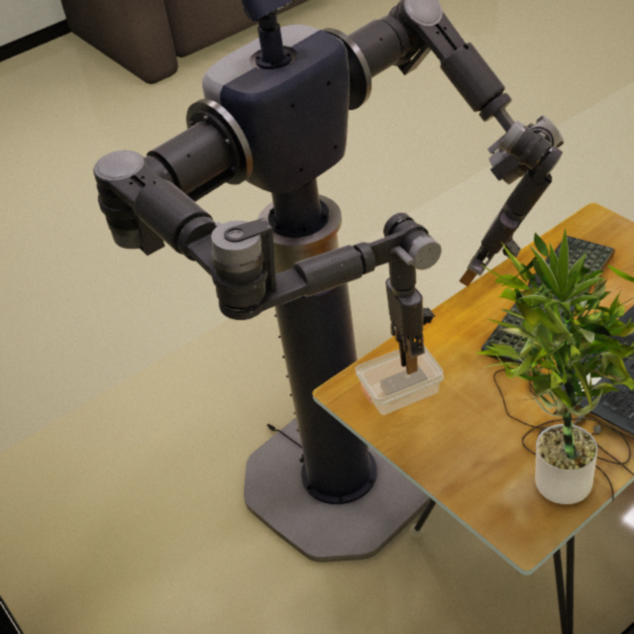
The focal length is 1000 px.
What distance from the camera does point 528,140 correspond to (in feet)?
5.782

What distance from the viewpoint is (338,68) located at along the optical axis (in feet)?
6.323

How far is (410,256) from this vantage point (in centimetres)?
165.9

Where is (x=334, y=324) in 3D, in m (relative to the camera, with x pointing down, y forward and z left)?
(0.017, 2.302, -0.040)

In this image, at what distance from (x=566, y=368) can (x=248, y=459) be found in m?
1.412

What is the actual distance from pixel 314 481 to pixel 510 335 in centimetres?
82.9

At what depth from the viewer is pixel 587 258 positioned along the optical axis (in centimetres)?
229.5

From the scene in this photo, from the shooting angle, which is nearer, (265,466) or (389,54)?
(389,54)

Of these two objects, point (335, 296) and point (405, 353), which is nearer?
point (405, 353)

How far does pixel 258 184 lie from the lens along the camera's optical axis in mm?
2009

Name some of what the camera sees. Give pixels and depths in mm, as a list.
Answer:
- tall plant [562, 341]: 1540 mm
- clear plastic box [415, 397]: 2043 mm

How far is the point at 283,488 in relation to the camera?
2778mm

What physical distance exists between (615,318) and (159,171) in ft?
2.737

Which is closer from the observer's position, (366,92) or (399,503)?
(366,92)

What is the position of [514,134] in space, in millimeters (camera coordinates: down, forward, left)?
(-324, 1763, -350)

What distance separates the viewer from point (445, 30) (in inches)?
82.95

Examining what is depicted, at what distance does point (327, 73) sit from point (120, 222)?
490 mm

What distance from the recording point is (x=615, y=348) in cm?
160.2
